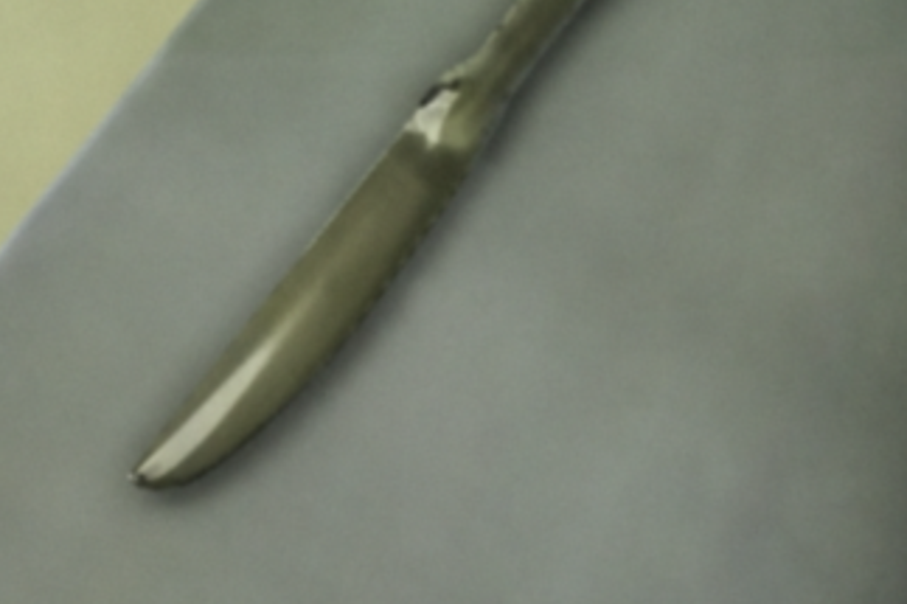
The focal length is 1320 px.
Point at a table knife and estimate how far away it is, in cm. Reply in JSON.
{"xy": [318, 285], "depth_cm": 26.9}
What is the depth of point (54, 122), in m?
1.306
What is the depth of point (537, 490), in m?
0.253
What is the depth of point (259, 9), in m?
0.310
